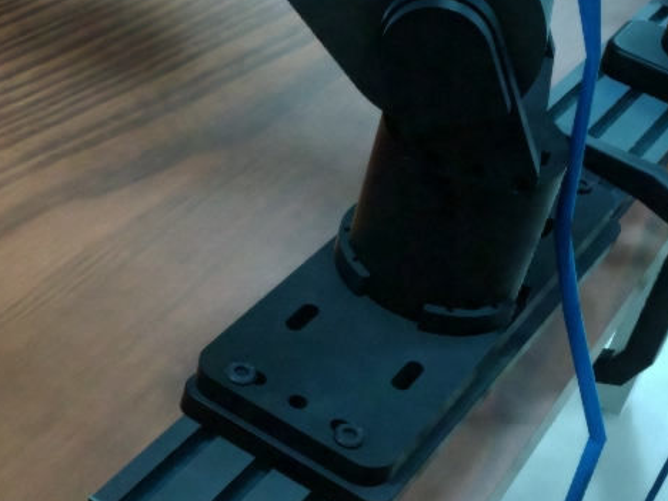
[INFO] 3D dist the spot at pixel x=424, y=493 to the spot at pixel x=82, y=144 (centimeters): 21.2
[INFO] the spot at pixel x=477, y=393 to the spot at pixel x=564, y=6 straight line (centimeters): 36.3
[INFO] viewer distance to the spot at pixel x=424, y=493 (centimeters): 45.2
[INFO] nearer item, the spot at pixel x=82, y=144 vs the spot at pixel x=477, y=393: spot at pixel x=477, y=393
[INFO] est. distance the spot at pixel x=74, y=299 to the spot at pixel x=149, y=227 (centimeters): 5.3
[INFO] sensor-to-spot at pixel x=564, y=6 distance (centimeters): 76.5
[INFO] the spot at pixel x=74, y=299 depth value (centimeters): 49.1
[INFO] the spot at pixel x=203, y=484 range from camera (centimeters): 41.2
